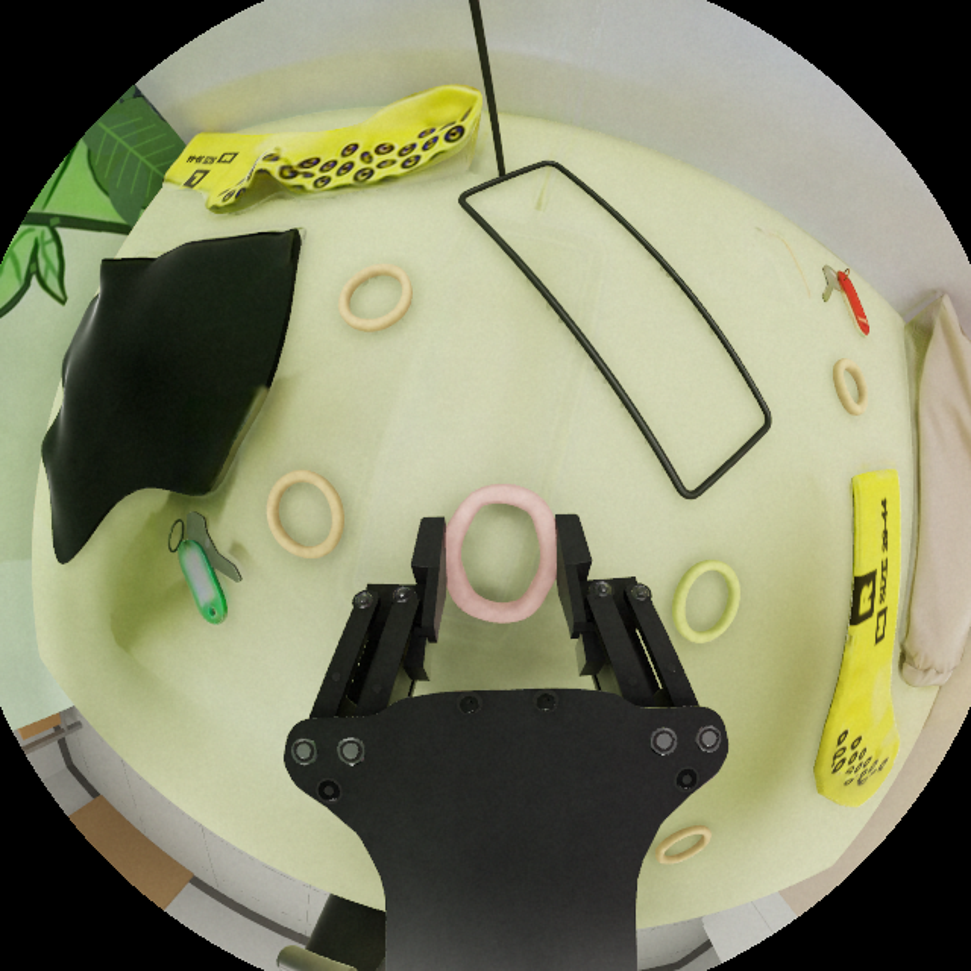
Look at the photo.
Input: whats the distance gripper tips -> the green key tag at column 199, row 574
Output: Approximately 0.161 m
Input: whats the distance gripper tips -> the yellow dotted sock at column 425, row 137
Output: Approximately 0.243 m
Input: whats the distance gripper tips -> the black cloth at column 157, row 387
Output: Approximately 0.200 m
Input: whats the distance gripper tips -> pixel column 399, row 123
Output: Approximately 0.272 m
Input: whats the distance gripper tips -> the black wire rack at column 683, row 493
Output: Approximately 0.091 m
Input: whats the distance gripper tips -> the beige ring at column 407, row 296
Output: Approximately 0.118 m
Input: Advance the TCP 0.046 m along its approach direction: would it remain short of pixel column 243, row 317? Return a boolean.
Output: True
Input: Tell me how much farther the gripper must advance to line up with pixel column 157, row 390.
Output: Approximately 0.064 m
